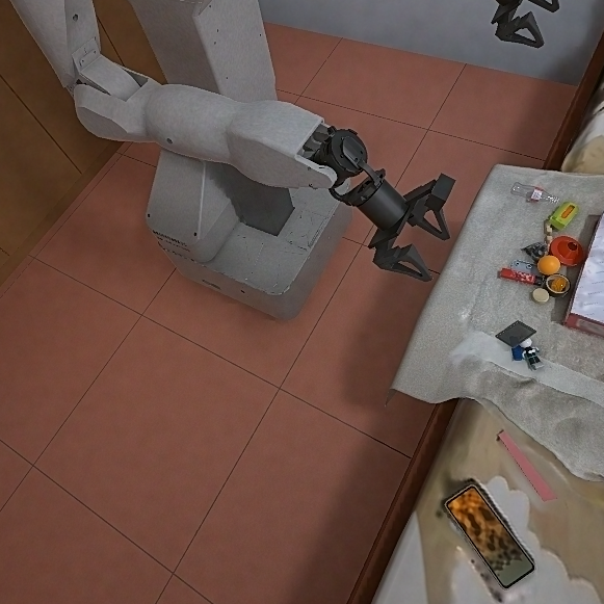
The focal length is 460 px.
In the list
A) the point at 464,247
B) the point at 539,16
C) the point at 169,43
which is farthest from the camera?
the point at 539,16

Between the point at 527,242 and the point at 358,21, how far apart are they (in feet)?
5.143

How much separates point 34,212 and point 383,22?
5.534 feet

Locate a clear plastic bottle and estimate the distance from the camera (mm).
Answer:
(537, 197), 1061 mm

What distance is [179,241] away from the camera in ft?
4.516

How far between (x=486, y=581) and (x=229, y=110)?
0.875 metres

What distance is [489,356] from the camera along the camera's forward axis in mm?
948

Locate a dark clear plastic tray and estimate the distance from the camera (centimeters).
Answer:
(516, 331), 94.7 centimeters

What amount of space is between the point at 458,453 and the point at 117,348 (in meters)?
1.221

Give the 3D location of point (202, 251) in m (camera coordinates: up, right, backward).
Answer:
(0.155, -0.304, -1.398)

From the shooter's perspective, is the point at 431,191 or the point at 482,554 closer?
the point at 431,191

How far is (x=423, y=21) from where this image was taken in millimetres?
1943

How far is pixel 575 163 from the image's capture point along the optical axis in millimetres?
1151

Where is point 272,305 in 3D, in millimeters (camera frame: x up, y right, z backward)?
(-10, -91, -1437)

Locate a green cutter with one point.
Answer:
(560, 214)

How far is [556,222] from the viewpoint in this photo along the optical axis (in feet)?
3.370

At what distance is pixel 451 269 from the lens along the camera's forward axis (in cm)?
104.0

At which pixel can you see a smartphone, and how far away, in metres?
(482, 530), 0.823 metres

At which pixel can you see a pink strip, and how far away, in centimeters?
[526, 466], 86.2 centimeters

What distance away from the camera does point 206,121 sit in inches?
26.80

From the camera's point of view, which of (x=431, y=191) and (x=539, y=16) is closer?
(x=431, y=191)

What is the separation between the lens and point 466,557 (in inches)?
32.20
